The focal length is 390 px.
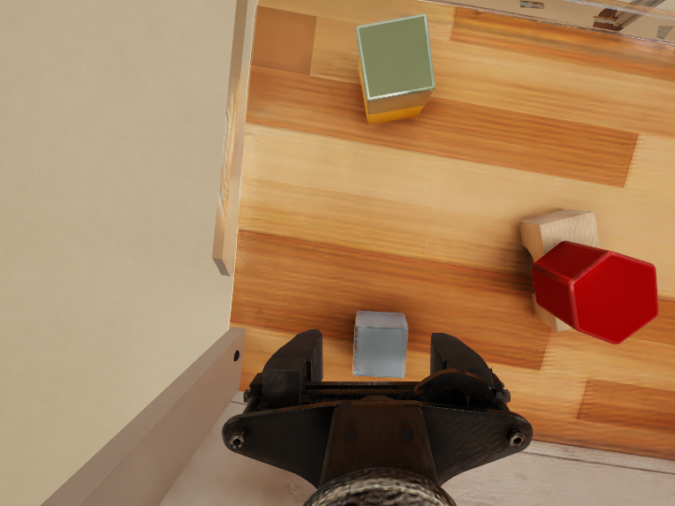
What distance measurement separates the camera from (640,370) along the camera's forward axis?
226 millimetres

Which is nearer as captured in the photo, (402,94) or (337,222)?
(402,94)

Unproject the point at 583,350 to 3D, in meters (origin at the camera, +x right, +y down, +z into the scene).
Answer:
(0.158, 0.062, 0.228)

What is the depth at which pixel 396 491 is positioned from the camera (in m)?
0.07

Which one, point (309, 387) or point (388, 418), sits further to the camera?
point (309, 387)

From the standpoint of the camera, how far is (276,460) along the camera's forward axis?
128 millimetres

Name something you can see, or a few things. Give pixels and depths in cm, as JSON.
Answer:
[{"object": "red block", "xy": [591, 284], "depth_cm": 15.3}, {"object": "green block", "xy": [398, 64], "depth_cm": 16.0}, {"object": "blue block", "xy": [376, 350], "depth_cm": 21.0}, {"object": "natural wood arch", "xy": [532, 237], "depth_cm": 20.5}]

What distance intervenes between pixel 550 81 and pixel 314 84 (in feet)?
0.43

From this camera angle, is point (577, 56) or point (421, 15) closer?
point (421, 15)

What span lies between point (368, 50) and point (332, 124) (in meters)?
0.07

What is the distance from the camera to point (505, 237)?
0.22m

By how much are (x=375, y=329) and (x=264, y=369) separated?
8.1cm

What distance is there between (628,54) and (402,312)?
193 millimetres

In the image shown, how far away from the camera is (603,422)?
23.4cm

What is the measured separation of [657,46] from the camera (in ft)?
0.66

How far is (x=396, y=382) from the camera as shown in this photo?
14.8 centimetres

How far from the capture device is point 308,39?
21.9cm

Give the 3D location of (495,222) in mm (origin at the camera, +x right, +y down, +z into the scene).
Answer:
(96, -18, 222)
